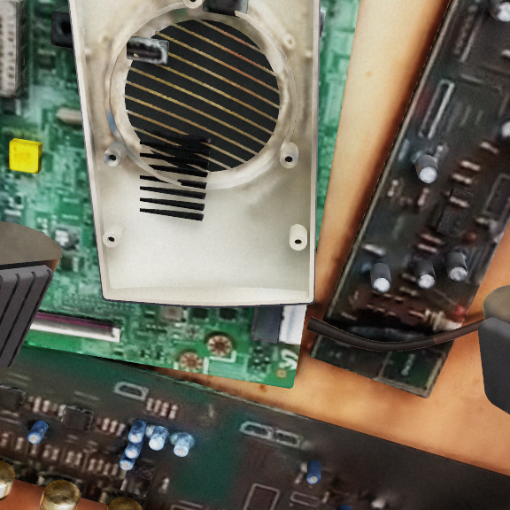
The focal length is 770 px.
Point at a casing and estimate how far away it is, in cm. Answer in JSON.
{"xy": [233, 68], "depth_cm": 23.1}
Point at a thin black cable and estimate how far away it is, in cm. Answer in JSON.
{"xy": [339, 336], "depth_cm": 26.9}
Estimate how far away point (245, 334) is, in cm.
28.0
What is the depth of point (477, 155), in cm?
24.7
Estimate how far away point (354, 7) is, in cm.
23.1
